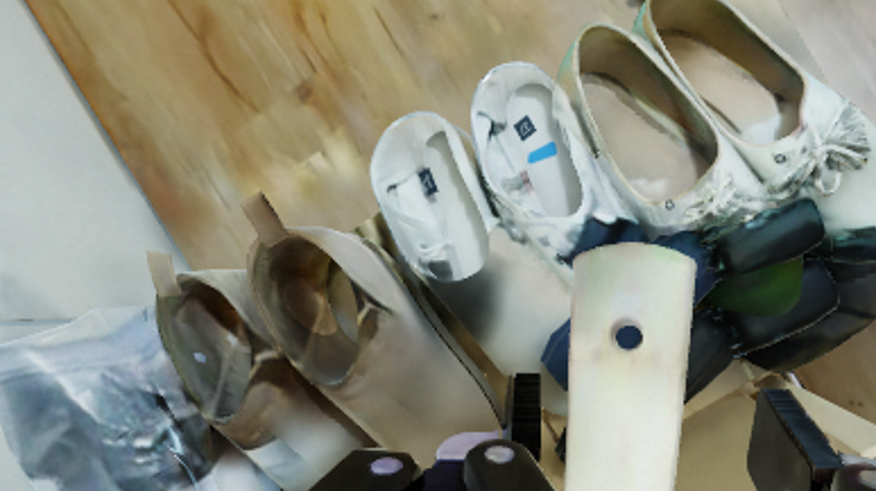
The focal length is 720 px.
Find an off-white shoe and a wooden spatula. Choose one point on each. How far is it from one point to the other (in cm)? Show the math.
Off-white shoe: at (863, 197), depth ≈ 49.1 cm
Wooden spatula: at (641, 442), depth ≈ 16.0 cm
Gap across the image ≈ 23.4 cm
Depth gap = 49.1 - 16.0 = 33.1 cm
Total distance = √(gap across the image² + depth gap²) = √(23.4² + 33.1²) = 40.5 cm
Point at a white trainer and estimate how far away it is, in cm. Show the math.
Pixel: (569, 188)
Edge pixels: (498, 200), (583, 148)
Size in pixels = √((583 - 498)² + (200 - 148)²) = 100 px
Physical size ≈ 7.3 cm
Distance from the camera = focal length · physical size / size in pixels = 720 · 7.3 / 100 = 52.6 cm
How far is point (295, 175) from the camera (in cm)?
106.3
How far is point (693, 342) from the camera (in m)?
0.514
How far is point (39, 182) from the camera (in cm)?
88.1
